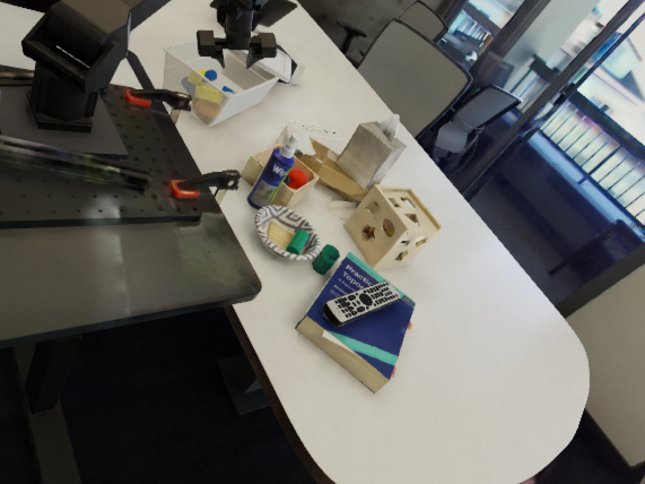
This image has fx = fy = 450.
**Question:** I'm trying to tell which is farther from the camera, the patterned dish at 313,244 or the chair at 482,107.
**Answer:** the chair

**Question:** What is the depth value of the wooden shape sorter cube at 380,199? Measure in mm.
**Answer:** around 1026 mm

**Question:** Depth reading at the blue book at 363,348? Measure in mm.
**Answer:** around 794 mm

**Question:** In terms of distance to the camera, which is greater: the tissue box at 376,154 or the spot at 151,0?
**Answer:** the tissue box at 376,154

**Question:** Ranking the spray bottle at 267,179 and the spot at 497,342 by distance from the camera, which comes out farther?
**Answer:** the spot at 497,342

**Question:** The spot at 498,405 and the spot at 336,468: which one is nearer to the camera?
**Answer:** the spot at 336,468

